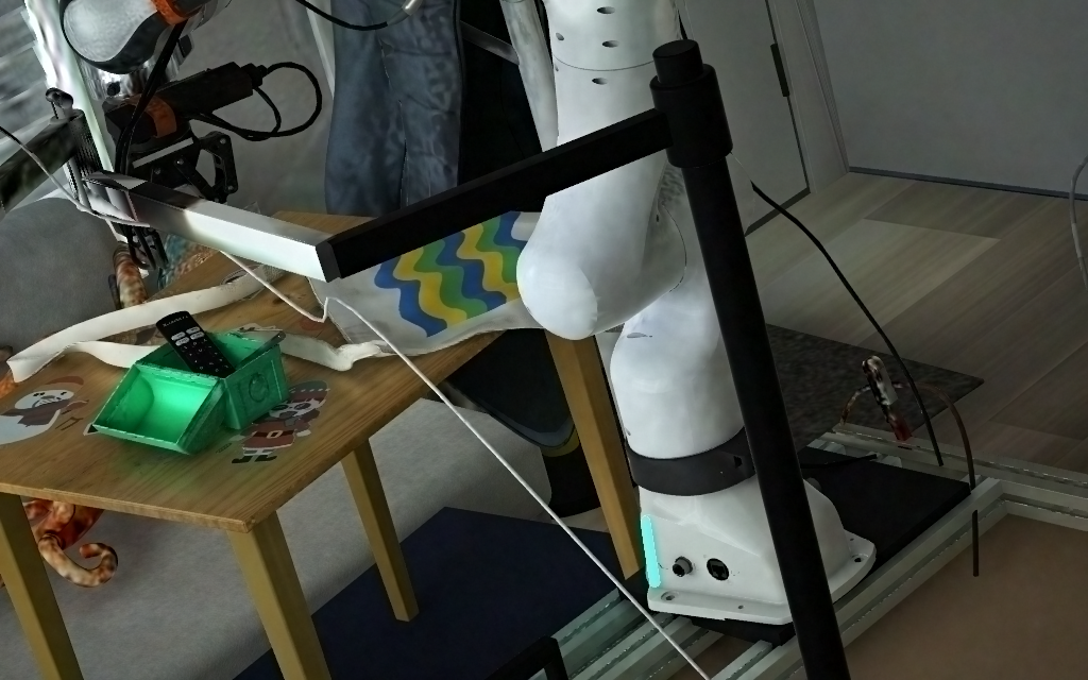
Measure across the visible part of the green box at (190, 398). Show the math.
True size ≈ 17.6 cm
Endpoints: (109, 398), (284, 399)
Size in pixels = sqrt((284 - 109)^2 + (399 - 398)^2) = 175 px
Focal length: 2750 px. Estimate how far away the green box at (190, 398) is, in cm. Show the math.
Depth = focal length * true size / size in pixels = 2750 * 17.6 / 175 = 276.6 cm
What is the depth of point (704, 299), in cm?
243.0
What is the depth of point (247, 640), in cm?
346.2
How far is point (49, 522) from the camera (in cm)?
357.7
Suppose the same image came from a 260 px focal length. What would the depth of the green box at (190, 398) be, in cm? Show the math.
Depth = focal length * true size / size in pixels = 260 * 17.6 / 175 = 26.1 cm
